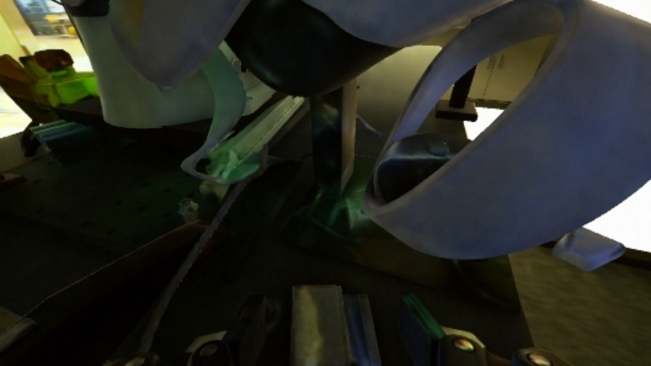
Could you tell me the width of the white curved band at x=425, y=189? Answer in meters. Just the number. 0.083
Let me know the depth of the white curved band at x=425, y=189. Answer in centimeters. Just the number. 6.0
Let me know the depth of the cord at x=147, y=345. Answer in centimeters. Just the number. 11.5
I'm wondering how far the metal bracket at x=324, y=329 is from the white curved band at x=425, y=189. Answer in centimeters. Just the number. 9.8
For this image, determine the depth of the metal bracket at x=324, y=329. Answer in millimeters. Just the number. 123
